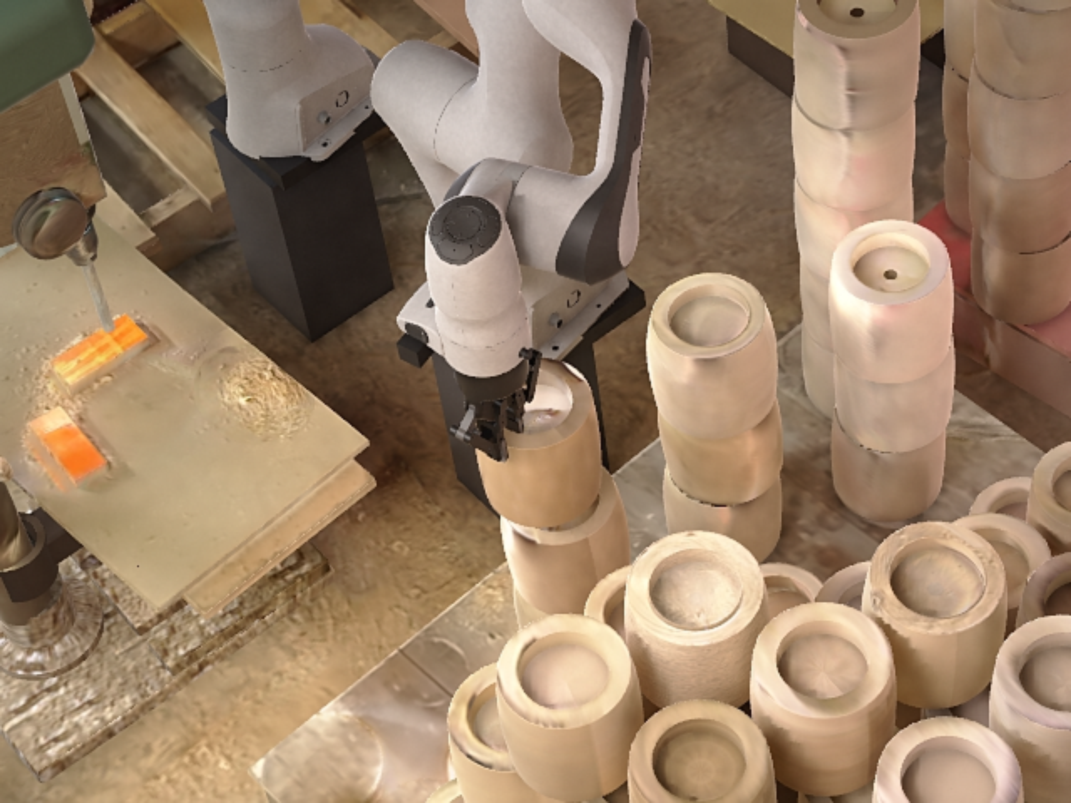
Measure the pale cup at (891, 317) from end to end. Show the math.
Real span ≈ 18.0 cm
Opposite edges: (891, 219), (891, 383)
Span in the image = 383 − 219 = 164 px
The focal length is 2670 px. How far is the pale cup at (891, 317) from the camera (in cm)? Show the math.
Depth = focal length × real span ÷ span in the image = 2670 × 18.0 ÷ 164 = 293.0 cm
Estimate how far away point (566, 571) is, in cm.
287.8
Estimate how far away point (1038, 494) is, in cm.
283.3
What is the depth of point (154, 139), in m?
3.707
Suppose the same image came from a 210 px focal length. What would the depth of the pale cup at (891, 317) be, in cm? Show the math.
Depth = focal length × real span ÷ span in the image = 210 × 18.0 ÷ 164 = 23.0 cm
